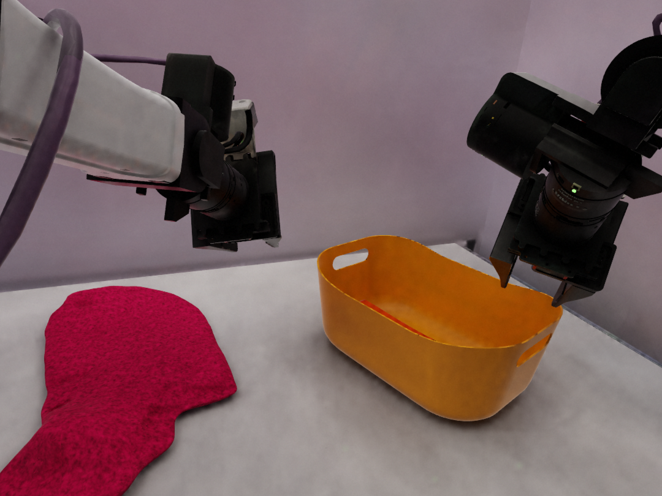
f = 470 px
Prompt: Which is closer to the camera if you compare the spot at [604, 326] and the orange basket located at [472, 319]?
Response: orange basket located at [472, 319]

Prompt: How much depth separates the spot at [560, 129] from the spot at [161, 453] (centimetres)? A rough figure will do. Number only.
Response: 12

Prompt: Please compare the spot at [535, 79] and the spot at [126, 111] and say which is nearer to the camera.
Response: spot at [126, 111]

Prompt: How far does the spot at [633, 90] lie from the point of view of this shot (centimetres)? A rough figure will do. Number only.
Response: 30

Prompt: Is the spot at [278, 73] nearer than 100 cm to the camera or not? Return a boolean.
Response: true

